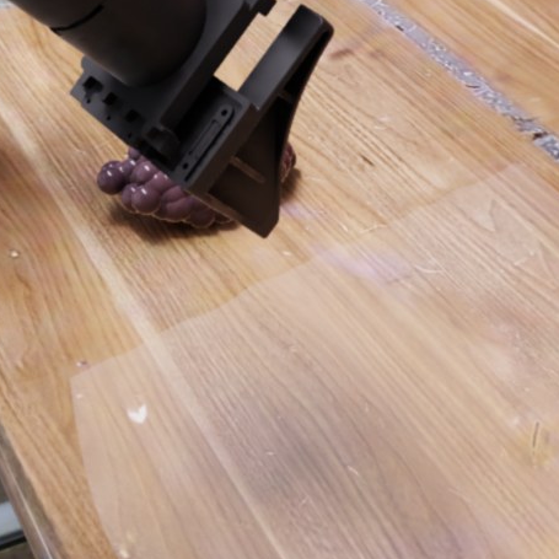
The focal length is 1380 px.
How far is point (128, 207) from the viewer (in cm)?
91.7

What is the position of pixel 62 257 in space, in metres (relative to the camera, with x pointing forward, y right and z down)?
(0.905, -0.143, -0.015)

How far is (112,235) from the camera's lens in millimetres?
927

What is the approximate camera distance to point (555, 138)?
3.404 ft

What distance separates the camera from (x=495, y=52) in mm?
1147

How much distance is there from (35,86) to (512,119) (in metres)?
0.374

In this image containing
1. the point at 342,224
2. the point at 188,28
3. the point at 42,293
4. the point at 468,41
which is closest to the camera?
the point at 188,28

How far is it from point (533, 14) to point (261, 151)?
0.611 meters

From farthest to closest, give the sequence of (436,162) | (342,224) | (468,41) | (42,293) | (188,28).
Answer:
(468,41) > (436,162) > (342,224) > (42,293) > (188,28)

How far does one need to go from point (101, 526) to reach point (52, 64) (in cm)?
51.1

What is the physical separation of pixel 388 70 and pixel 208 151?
516mm

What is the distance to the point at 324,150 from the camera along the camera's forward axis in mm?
1018

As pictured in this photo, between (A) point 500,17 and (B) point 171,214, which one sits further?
(A) point 500,17

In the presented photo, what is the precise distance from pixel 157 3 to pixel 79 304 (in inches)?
11.85

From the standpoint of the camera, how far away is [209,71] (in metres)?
0.630

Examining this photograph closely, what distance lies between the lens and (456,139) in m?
1.034

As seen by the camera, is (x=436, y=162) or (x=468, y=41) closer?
(x=436, y=162)

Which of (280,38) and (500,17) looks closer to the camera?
(280,38)

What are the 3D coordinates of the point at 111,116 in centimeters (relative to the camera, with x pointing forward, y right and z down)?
(65.6, -8.0, -7.8)

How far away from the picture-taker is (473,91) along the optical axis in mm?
1093

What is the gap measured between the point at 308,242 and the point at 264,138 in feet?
0.875

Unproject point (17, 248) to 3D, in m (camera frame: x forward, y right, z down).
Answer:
(0.912, -0.173, -0.020)

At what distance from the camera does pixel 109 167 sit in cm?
92.0
